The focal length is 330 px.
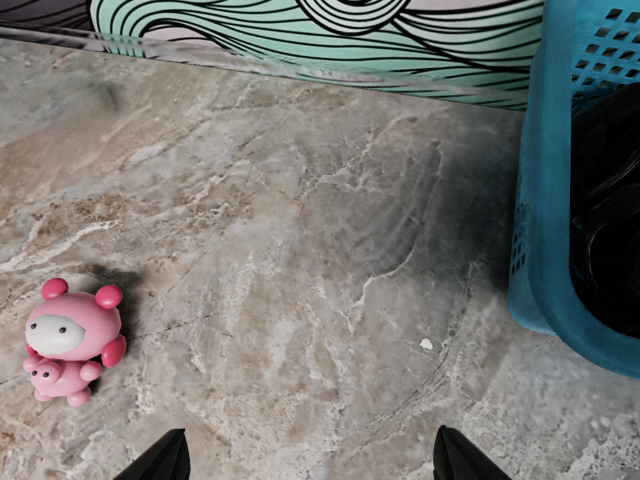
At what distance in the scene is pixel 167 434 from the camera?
79 mm

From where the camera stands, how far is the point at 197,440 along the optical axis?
217mm

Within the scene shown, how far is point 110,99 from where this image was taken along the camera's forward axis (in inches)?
12.62

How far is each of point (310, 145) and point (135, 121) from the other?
16.6 centimetres

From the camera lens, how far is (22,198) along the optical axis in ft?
0.92

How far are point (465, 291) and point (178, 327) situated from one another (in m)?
0.21

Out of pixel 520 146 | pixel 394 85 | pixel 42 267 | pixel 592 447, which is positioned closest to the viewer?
pixel 592 447

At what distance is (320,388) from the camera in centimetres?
22.8

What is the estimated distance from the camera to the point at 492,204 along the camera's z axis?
10.98 inches

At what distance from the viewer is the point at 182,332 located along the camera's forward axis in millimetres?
241

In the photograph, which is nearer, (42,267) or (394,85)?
(42,267)

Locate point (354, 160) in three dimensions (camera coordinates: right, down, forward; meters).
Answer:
(0.031, -0.070, 0.295)

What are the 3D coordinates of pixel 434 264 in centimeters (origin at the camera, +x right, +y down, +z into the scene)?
(9.0, 1.9, 26.0)

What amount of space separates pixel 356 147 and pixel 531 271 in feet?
0.62

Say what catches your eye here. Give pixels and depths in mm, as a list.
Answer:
- small pink figurine (94, 319): 211 mm
- teal plastic basket (537, 267): 151 mm

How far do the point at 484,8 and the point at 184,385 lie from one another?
0.38 metres

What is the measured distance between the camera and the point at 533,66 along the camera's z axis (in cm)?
21.2

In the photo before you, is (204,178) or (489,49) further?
(489,49)
